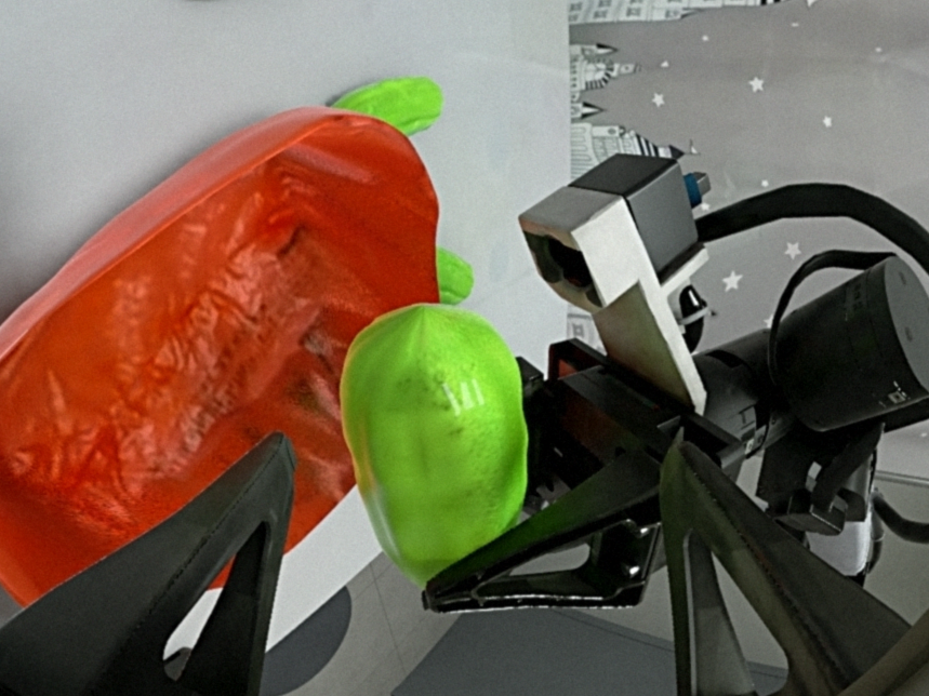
**How far are the pincers' tips from point column 167, row 14 (cm)?**
26.8 cm

**Quick sanity check: is the green vegetable at pixel column 420, row 376 closer than 1 cm to the end effector tips? Return a boolean.**
False

**Compare point column 861, row 557 and point column 638, row 388: which is nearer the fingertips?**
Point column 638, row 388

